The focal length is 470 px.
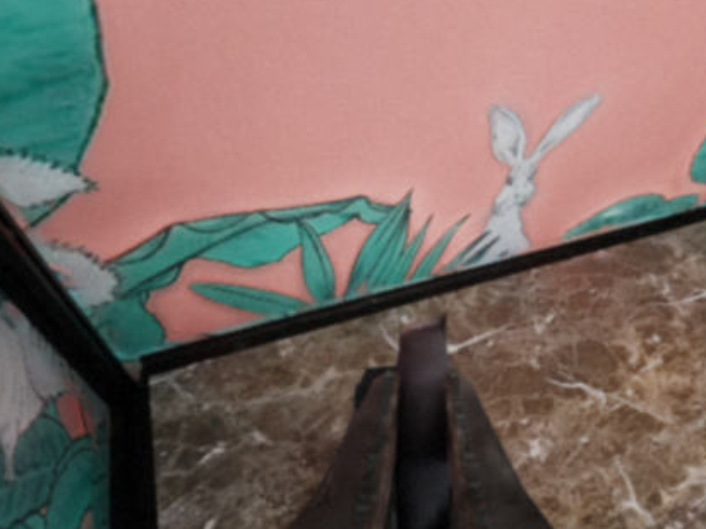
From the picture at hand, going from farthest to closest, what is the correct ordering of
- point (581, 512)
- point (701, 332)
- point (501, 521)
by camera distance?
point (701, 332), point (581, 512), point (501, 521)

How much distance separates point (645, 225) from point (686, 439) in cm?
40.2

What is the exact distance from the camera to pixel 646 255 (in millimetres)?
715

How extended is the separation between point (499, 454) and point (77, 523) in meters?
0.557

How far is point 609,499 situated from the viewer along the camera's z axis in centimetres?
49.4

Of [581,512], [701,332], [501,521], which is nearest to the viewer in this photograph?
[501,521]

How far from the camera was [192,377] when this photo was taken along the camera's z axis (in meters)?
0.608

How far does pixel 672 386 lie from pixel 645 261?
0.741ft

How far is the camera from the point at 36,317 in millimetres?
502

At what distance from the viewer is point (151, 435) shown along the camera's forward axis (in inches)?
22.80

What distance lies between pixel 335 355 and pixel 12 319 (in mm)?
320

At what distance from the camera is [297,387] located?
1.948ft

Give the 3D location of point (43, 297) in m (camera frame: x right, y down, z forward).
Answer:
(-0.270, 0.029, 0.484)

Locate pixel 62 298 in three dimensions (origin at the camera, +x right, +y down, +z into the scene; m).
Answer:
(-0.275, 0.033, 0.524)

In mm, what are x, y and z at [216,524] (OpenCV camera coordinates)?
(-125, 260, 507)

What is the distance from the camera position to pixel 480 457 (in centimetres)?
7.2

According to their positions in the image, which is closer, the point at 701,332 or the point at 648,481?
the point at 648,481

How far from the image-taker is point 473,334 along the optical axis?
0.632 metres

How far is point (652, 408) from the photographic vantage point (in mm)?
555

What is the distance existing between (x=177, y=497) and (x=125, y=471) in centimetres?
9.7

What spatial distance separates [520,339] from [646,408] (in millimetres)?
181

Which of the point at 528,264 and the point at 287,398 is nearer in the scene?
the point at 287,398
